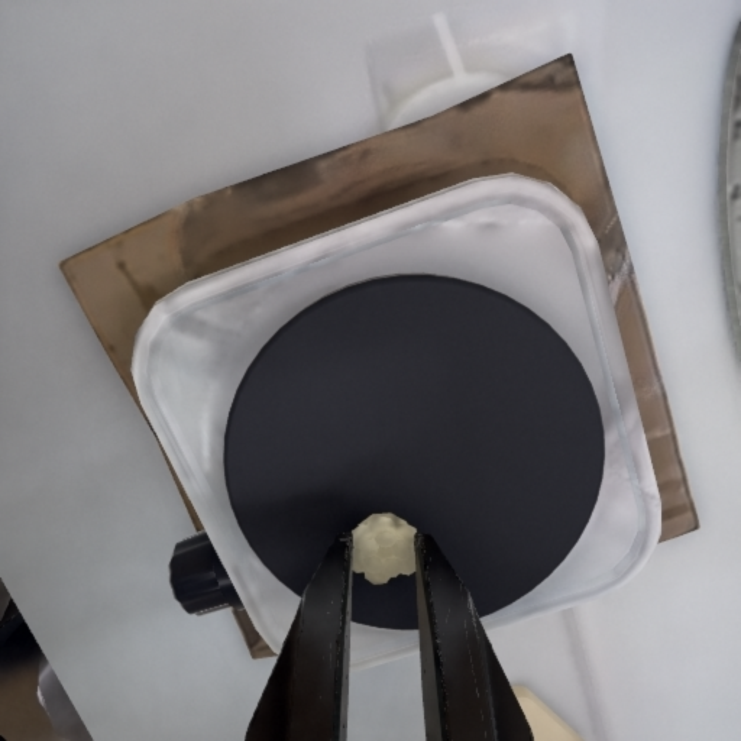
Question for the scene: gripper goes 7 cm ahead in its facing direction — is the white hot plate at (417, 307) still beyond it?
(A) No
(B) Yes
A

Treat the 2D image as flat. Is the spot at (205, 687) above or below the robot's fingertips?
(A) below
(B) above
A

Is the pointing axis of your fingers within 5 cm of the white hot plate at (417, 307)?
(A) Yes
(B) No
A

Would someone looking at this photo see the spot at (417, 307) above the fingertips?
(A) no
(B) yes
B

